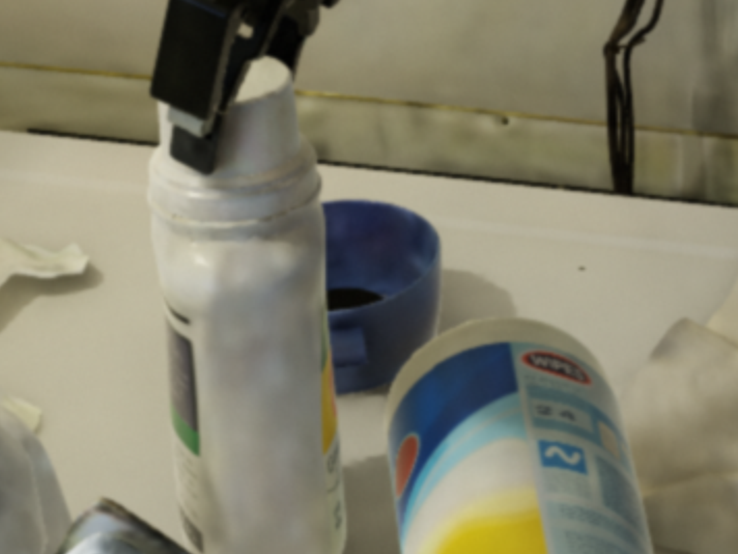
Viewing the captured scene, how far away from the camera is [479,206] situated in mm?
2195

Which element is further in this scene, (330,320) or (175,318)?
(330,320)

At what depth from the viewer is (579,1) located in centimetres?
227.2

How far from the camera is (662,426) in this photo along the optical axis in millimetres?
1986

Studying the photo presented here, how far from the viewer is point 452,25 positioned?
2.31 meters

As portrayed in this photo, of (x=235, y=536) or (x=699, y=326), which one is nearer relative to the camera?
(x=235, y=536)

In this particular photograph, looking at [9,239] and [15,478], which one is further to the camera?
[9,239]

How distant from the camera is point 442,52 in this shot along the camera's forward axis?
91.31 inches

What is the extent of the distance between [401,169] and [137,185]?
0.18 m

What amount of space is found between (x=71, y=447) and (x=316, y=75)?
1.250ft

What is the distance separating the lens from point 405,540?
6.018ft

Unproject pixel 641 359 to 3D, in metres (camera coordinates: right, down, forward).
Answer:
(0.132, 0.040, 2.062)

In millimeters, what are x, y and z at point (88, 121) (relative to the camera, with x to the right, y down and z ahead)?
(-160, -89, 2421)

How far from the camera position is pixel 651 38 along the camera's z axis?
89.32 inches

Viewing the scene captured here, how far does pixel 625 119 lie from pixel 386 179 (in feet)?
0.43

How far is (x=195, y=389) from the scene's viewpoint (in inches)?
71.81

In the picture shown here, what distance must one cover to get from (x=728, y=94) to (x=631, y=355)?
0.833 ft
